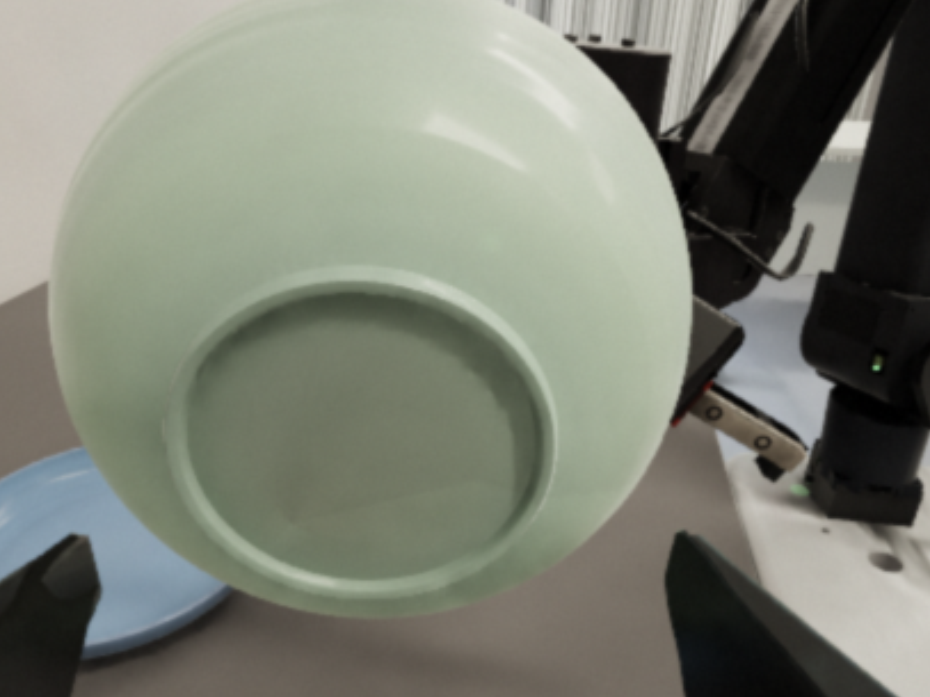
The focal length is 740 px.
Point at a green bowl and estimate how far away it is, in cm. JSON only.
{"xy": [398, 298], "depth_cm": 10.5}
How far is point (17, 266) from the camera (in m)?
0.87
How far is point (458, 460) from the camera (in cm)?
11.8
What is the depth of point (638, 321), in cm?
11.8
